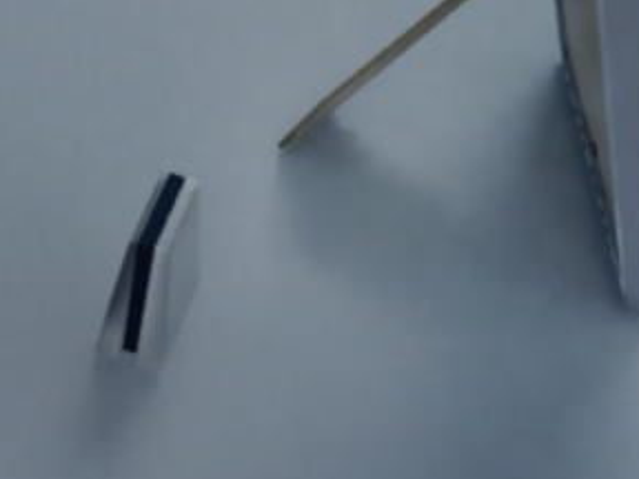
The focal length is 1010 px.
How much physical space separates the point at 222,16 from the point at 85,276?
0.509ft

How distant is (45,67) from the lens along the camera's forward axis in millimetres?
424

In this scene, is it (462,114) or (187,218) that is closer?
(187,218)

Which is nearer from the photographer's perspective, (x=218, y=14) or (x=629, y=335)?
(x=629, y=335)

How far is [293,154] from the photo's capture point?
0.424m

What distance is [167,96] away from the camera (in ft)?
1.407

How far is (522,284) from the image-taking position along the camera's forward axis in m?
0.408

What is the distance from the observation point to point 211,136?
1.380 ft

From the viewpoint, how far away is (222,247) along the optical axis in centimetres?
38.9

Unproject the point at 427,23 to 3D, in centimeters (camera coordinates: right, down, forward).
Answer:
(4.0, -8.1, 37.6)

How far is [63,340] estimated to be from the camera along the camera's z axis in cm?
35.2

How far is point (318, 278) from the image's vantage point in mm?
389

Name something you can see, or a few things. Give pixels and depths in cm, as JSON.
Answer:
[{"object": "tapered grey block", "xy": [154, 320], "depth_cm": 33.2}]

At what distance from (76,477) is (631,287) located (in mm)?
219

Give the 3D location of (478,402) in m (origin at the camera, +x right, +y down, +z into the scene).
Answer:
(0.058, 0.060, 0.371)

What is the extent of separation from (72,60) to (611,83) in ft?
0.761

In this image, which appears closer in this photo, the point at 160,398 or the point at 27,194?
the point at 160,398

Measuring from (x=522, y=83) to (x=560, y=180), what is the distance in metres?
0.061
